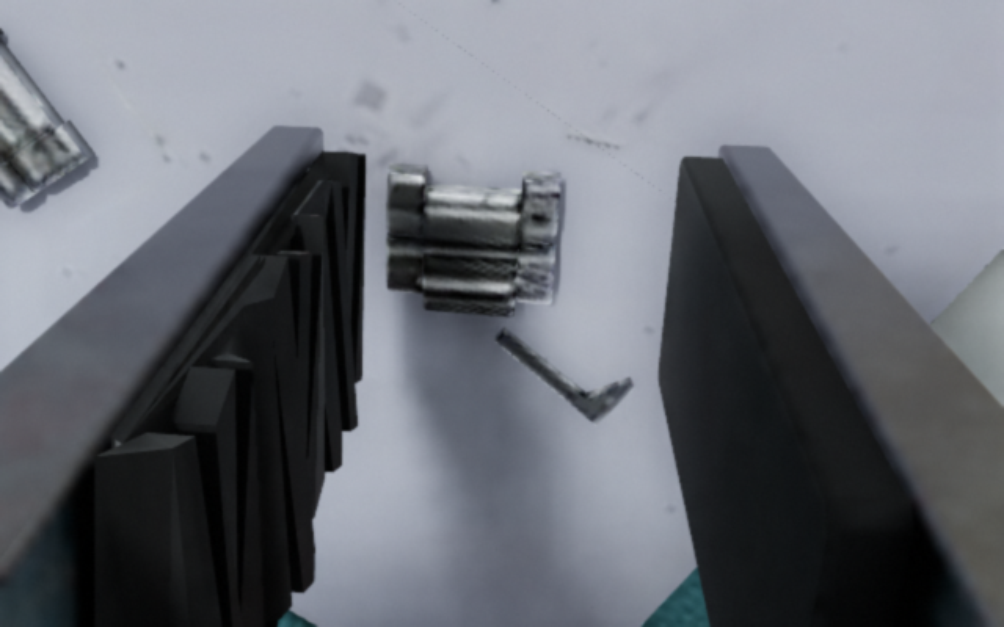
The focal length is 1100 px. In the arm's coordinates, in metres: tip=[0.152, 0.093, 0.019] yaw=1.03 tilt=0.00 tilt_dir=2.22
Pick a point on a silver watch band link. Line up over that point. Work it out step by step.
Silver watch band link: pixel (512, 246)
Spot straight below the gripper: (520, 162)
Error right in the picture ≈ 0.000 m
Error up in the picture ≈ -0.008 m
Picture right, in the arm's axes = (cos(yaw), sin(yaw)) = (cos(1.03), sin(1.03)) = (0.515, 0.857)
Picture up, in the arm's axes = (-sin(yaw), cos(yaw)) = (-0.857, 0.515)
Move = error right × picture right + error up × picture up = 0.000 × (0.515, 0.857) + (-0.008) × (-0.857, 0.515) = (0.007, -0.004) m
New position = tip + move = (0.152, 0.093) + (0.007, -0.004) = (0.159, 0.089) m
Distance to move = √(0.007² + (-0.004)²) = 0.008 m
Lined up before the move (within 0.02 m)? 0.008 < 0.02, so yes
